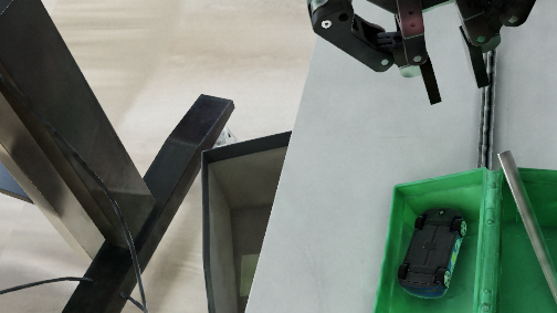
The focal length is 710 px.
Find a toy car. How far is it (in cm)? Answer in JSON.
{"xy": [437, 269], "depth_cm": 47.6}
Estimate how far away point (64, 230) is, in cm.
109.6
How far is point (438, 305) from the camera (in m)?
0.485
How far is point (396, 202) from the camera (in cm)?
52.1
